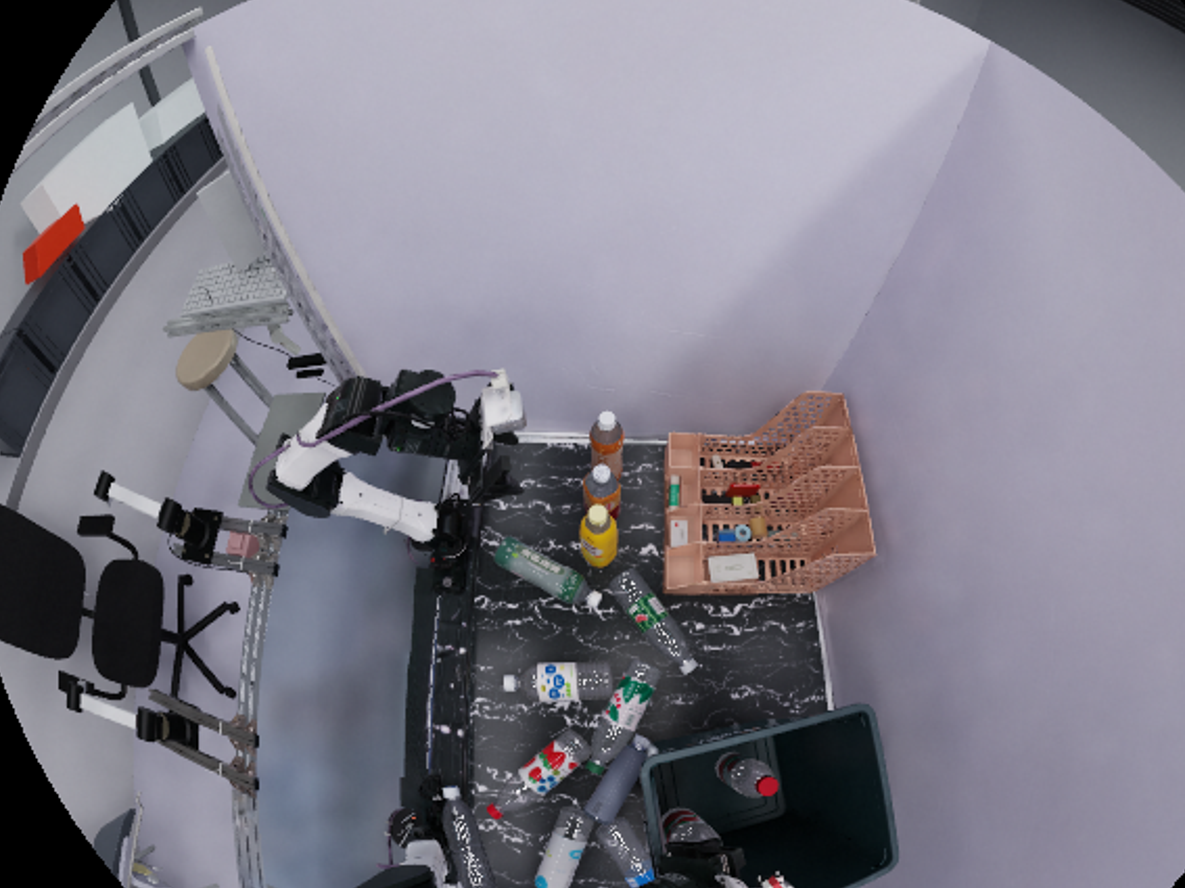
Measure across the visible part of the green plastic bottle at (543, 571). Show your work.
Real size ≈ 20.5 cm
Edges: (497, 547), (591, 597)
Size in pixels = √((591 − 497)² + (597 − 547)²) = 106 px
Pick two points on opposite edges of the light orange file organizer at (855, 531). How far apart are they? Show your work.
Real size ≈ 34.9 cm
Edges: (766, 424), (769, 593)
Size in pixels = √((769 − 766)² + (593 − 424)²) = 169 px
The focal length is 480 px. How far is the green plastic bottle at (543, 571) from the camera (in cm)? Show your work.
Depth = focal length × real size / size in pixels = 480 × 20.5 / 106 = 92.8 cm
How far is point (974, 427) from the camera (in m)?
0.51
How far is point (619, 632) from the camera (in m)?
0.87
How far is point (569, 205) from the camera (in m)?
0.62
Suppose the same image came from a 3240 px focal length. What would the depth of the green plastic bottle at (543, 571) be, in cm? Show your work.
Depth = focal length × real size / size in pixels = 3240 × 20.5 / 106 = 626.6 cm
